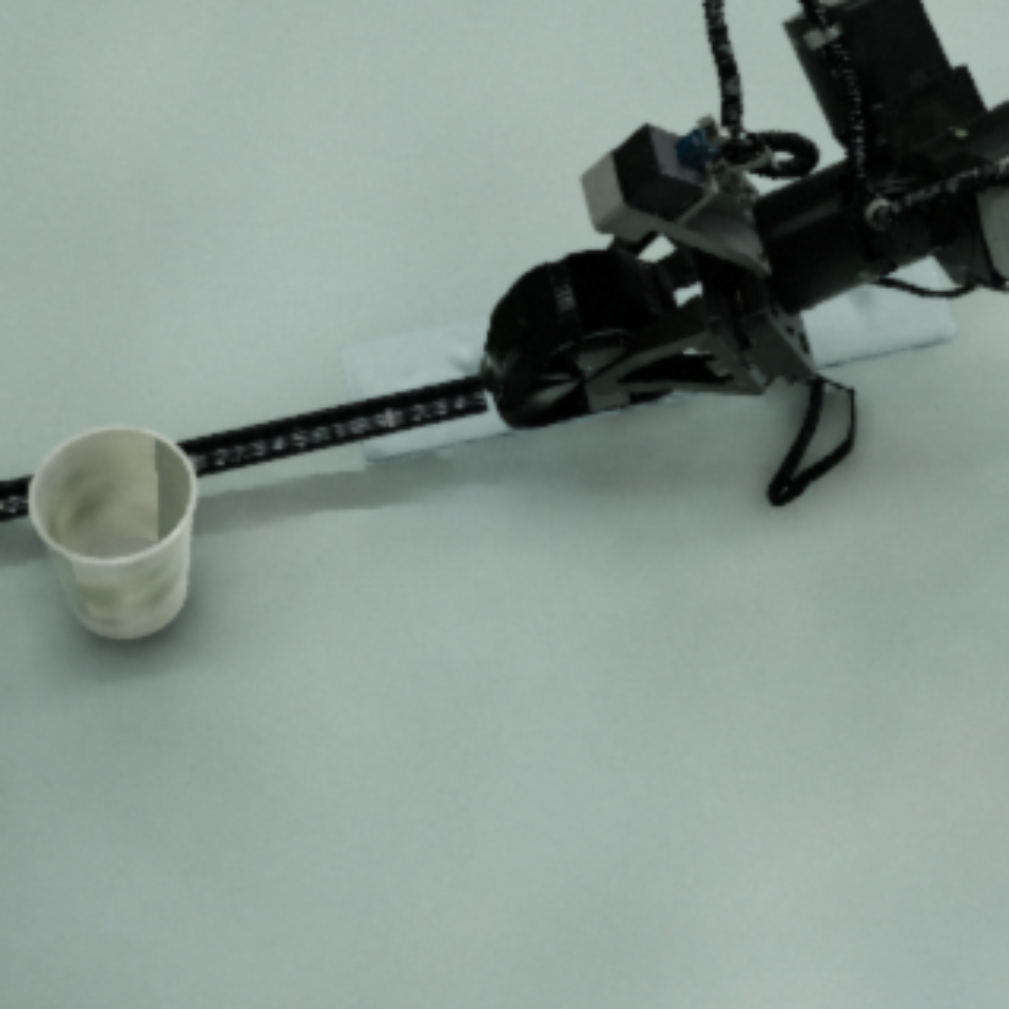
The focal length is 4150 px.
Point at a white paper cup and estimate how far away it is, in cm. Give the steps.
Location: (137, 510)
Edges: (112, 427), (112, 638)
Span in the image = 638 - 427 = 211 px
Physical span ≈ 9.9 cm
Distance from the camera = focal length × physical span / span in the image = 4150 × 9.9 / 211 = 194.7 cm
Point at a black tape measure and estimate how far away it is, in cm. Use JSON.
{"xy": [539, 352], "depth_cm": 189.0}
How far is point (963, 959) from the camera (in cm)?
182.7
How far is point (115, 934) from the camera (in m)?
1.804
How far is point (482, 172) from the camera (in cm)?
208.8
